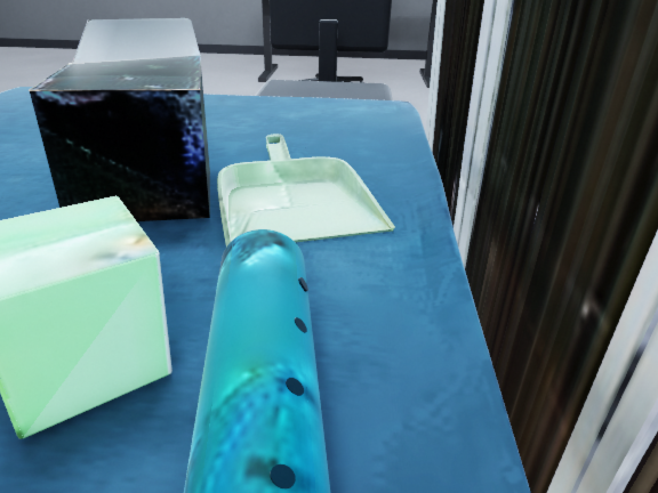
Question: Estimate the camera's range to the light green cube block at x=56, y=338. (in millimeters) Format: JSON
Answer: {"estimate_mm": 188}

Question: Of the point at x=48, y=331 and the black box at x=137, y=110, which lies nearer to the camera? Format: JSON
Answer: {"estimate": "point at x=48, y=331"}

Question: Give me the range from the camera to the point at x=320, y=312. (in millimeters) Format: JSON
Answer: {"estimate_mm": 278}

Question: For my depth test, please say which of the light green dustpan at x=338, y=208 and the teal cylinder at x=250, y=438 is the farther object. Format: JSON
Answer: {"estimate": "light green dustpan"}

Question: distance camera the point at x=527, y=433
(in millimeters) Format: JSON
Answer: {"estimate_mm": 443}

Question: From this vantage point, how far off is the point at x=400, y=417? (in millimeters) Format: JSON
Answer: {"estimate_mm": 216}

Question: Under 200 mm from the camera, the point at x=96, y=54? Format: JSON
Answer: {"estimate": false}

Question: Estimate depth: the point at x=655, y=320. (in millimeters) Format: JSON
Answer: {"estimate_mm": 258}

